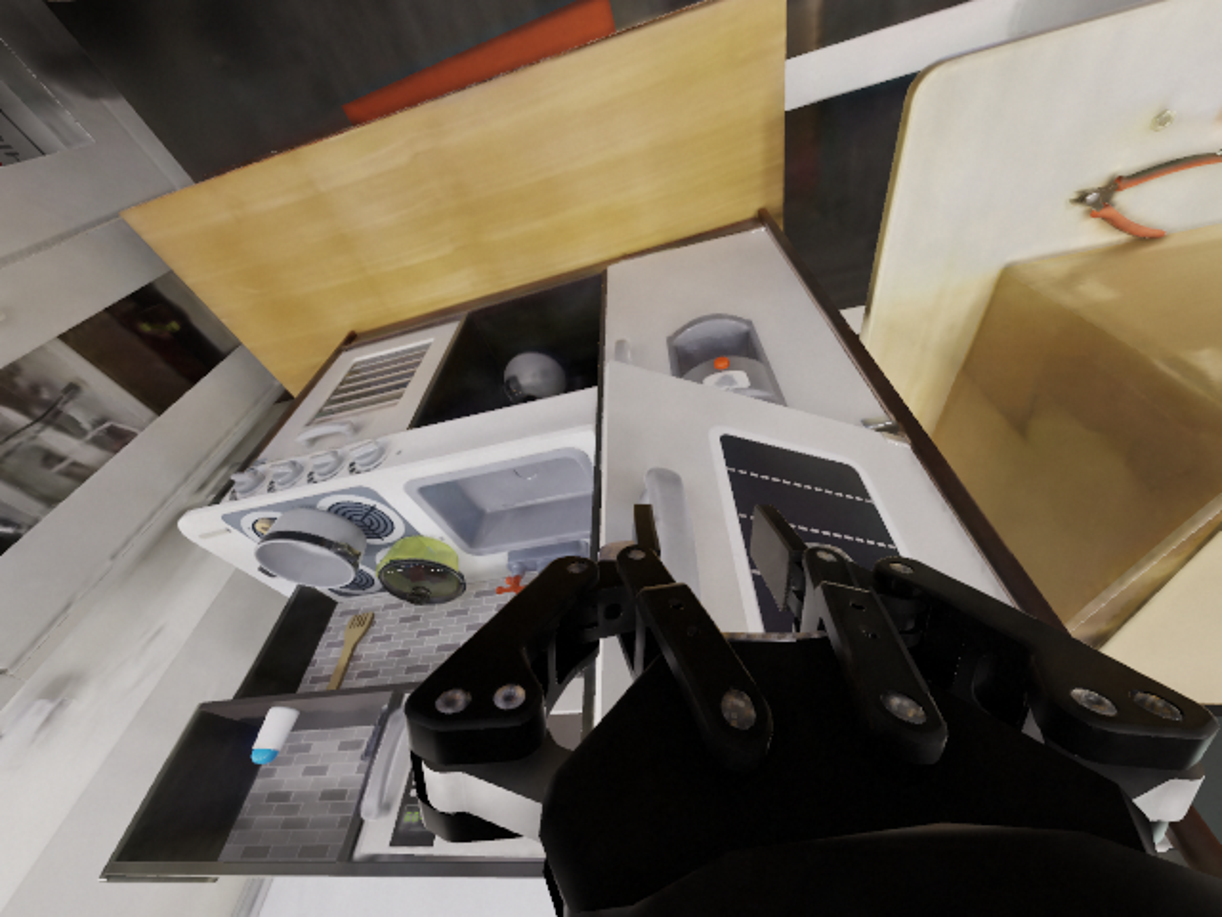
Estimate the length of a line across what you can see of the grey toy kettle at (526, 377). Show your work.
Physical span ≈ 12.6 cm
Endpoints: (504, 382), (563, 369)
Span in the image = √((563 - 504)² + (382 - 369)²) = 60 px
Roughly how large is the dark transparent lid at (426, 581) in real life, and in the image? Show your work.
Physical span ≈ 11.6 cm
Endpoints: (380, 581), (465, 581)
Span in the image = 465 - 380 = 85 px
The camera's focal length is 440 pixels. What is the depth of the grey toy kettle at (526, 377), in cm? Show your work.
Depth = focal length · physical span / span in the image = 440 · 12.6 / 60 = 92.4 cm
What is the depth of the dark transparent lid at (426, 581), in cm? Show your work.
Depth = focal length · physical span / span in the image = 440 · 11.6 / 85 = 60.0 cm
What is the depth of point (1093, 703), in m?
0.076
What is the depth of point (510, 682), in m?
0.080
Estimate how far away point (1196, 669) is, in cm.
60.3
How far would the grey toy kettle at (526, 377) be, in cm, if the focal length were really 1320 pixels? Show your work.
Depth = focal length · physical span / span in the image = 1320 · 12.6 / 60 = 277.2 cm
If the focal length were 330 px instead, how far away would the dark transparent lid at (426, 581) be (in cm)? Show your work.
Depth = focal length · physical span / span in the image = 330 · 11.6 / 85 = 45.0 cm
